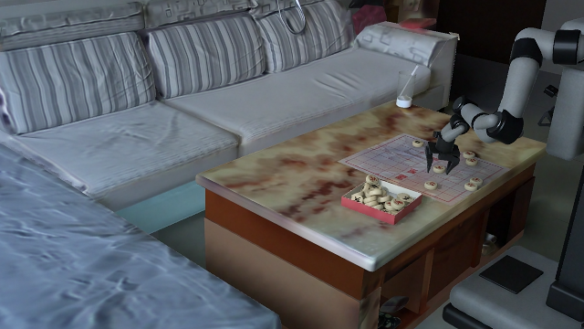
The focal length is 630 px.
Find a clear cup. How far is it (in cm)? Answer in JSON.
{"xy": [409, 88], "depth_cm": 300.9}
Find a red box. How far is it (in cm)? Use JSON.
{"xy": [405, 211], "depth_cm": 206.1}
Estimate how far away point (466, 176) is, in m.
2.357
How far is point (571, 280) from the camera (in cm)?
205.6
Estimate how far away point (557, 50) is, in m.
1.734
